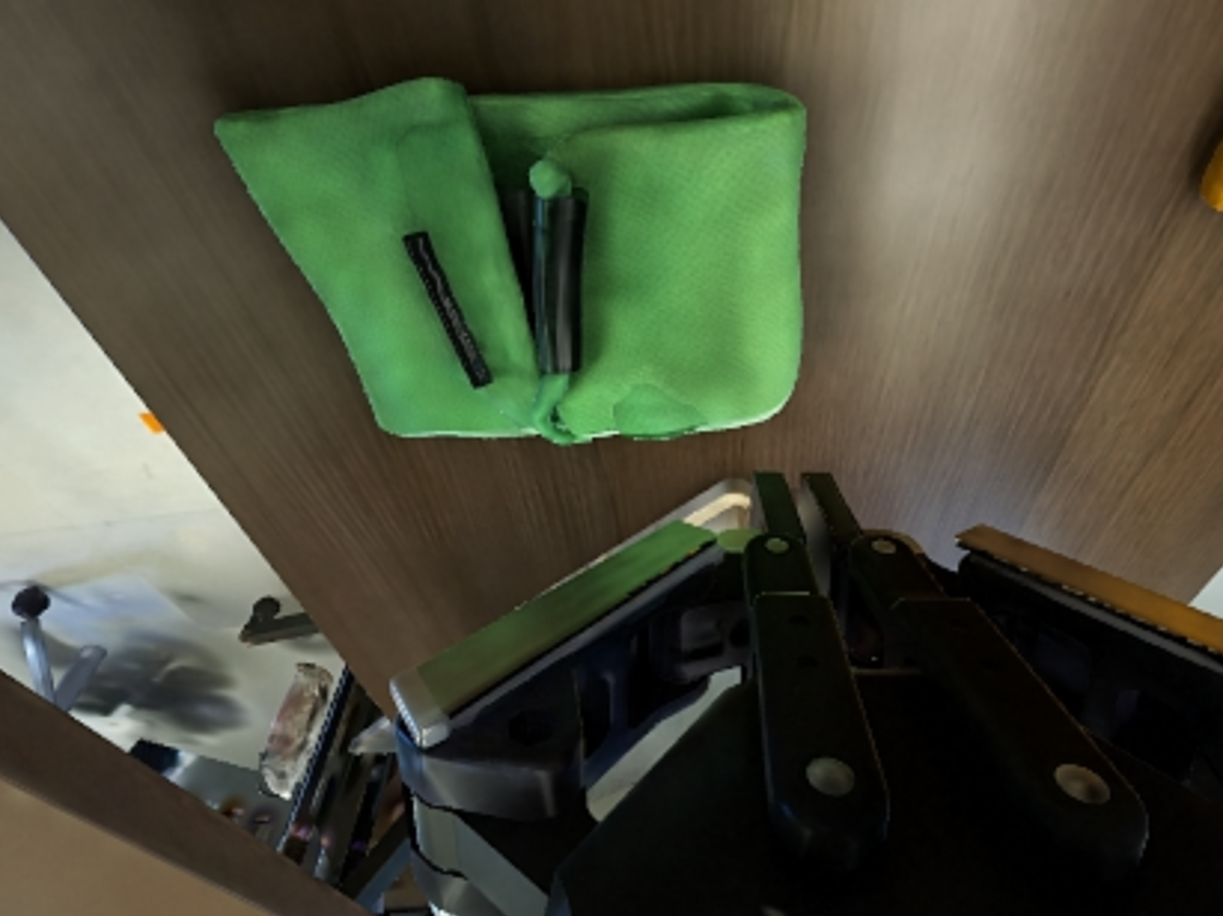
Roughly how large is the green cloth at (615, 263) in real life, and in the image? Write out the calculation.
Physical size ≈ 13.3 cm
Edge pixels: (292, 257), (800, 267)
Size in pixels = √((800 − 292)² + (267 − 257)²) = 508 px
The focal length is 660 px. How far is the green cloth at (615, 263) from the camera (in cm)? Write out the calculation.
Distance = focal length × physical size ÷ size in pixels = 660 × 13.3 ÷ 508 = 17.3 cm
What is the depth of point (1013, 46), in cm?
16.4
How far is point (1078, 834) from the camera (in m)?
0.063
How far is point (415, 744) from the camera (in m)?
0.078
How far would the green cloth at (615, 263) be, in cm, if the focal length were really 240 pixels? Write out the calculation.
Distance = focal length × physical size ÷ size in pixels = 240 × 13.3 ÷ 508 = 6.3 cm
